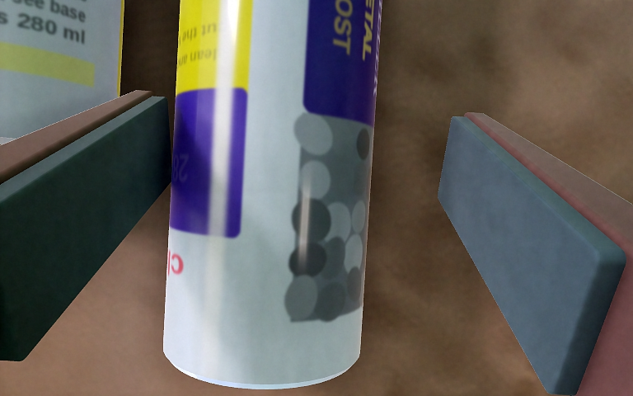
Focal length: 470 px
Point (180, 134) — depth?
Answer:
9.9 centimetres
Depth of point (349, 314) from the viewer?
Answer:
10.2 centimetres
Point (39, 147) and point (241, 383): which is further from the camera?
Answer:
Point (241, 383)
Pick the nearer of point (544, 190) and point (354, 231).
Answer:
Point (544, 190)
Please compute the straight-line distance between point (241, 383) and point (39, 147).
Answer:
5.7 centimetres
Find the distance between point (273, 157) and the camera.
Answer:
9.0 centimetres
